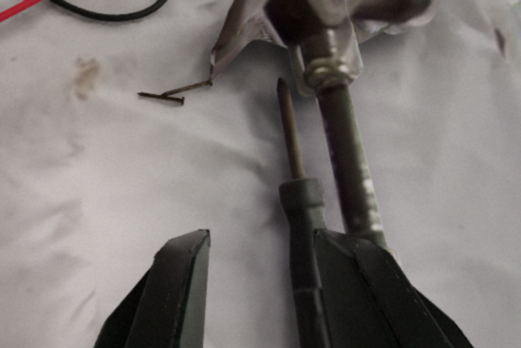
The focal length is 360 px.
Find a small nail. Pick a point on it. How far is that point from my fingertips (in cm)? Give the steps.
Where the fingertips would meet: at (261, 236), depth ≈ 10.4 cm
Small nail: at (188, 87), depth ≈ 17.1 cm
Forward = object depth − fingertip depth = 17.1 − 10.4 = 6.7 cm
Right of the fingertips ≈ -2.7 cm
Down from the fingertips ≈ -6.2 cm
Total distance = √(forward² + right² + down²) = √(6.7² + (-2.7)² + (-6.2)²) = 9.5 cm
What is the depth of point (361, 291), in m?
0.065
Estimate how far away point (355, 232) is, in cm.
14.4
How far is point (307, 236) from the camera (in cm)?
14.3
